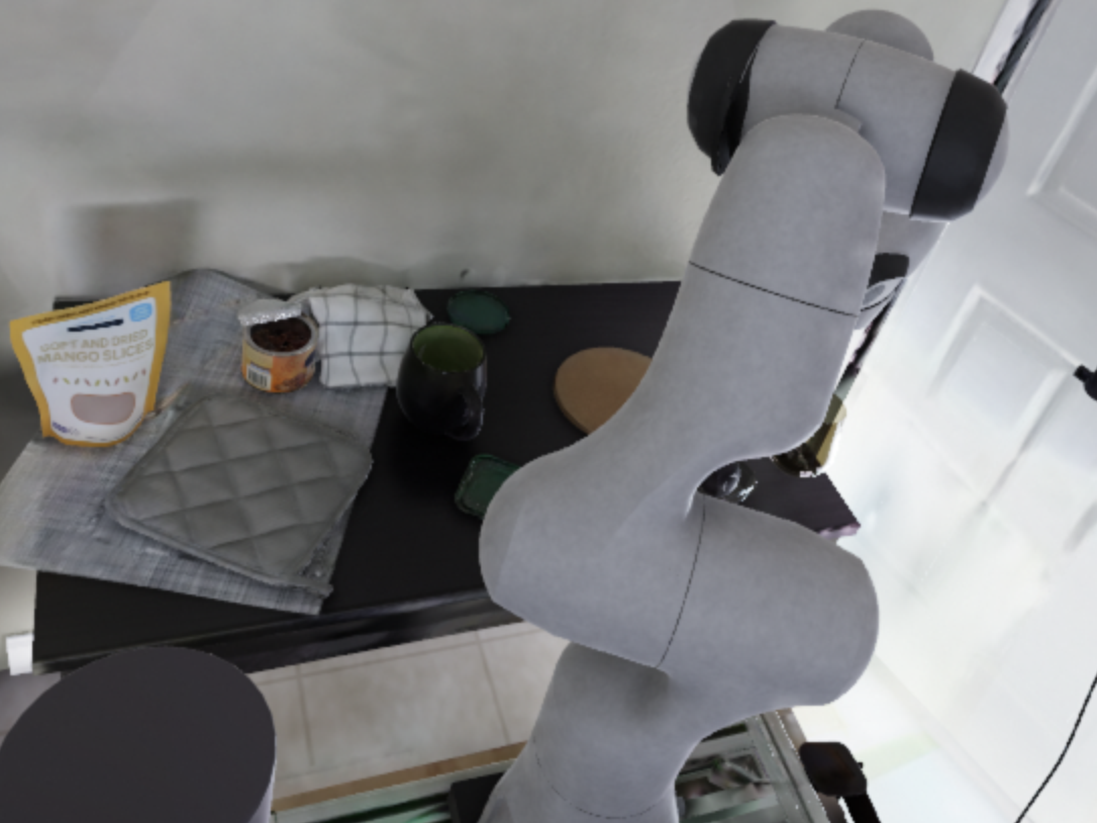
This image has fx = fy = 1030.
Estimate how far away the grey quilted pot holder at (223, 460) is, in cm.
110.6
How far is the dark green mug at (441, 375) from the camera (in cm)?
120.5
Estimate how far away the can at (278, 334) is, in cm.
122.5
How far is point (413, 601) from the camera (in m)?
1.034
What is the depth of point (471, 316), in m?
1.414
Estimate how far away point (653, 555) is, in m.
0.600
